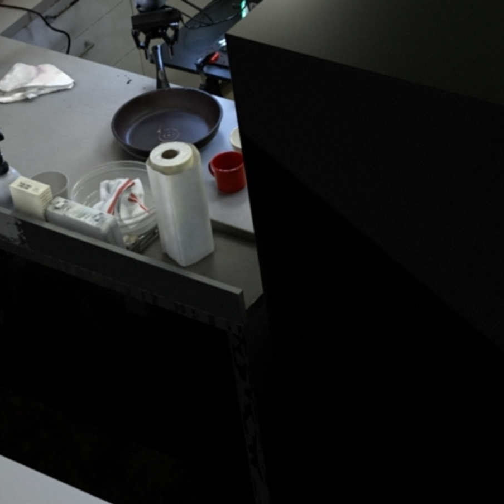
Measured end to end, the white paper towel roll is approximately thirty-one centimetres.
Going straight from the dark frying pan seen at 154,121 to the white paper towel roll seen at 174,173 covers sixty-nine centimetres.
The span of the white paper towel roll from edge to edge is fourteen centimetres.
